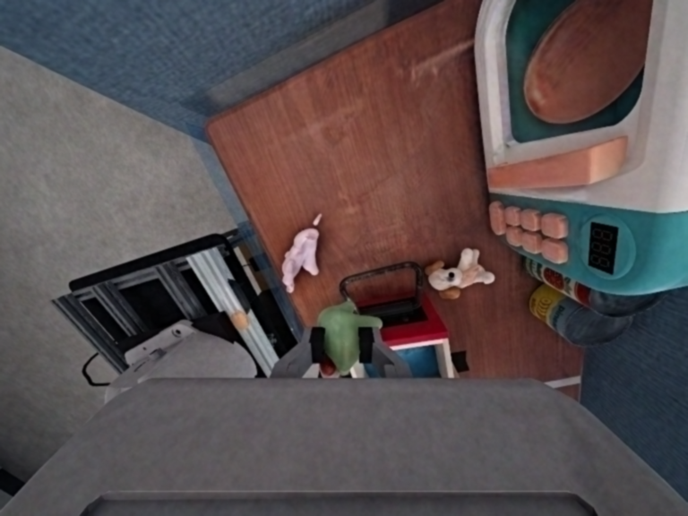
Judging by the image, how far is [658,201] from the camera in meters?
0.093

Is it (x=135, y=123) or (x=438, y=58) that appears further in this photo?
(x=135, y=123)

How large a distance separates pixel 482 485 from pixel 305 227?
0.245 m

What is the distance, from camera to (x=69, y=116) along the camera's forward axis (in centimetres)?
84.9

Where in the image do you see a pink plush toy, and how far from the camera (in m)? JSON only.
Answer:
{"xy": [306, 257], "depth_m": 0.256}

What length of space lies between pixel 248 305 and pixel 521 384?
1.060ft

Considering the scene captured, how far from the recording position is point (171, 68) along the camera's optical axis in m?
0.191

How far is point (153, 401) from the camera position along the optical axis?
8.3 cm

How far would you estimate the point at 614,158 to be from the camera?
10.3 cm

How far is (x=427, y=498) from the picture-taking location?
6.0 centimetres

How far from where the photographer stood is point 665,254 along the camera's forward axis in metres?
0.099

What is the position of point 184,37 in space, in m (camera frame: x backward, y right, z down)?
(-0.171, -0.136, -0.189)

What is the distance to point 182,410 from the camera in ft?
0.262

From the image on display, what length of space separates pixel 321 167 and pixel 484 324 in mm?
313

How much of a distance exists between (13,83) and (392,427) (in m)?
1.747

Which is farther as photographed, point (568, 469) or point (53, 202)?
point (53, 202)

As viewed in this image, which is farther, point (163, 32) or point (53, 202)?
point (53, 202)

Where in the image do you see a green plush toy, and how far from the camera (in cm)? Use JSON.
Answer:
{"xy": [344, 336], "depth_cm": 13.0}

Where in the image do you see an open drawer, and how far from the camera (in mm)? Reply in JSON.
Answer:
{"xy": [416, 328], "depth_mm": 215}

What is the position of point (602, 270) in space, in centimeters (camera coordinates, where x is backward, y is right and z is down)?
(-12.6, 16.4, 0.8)
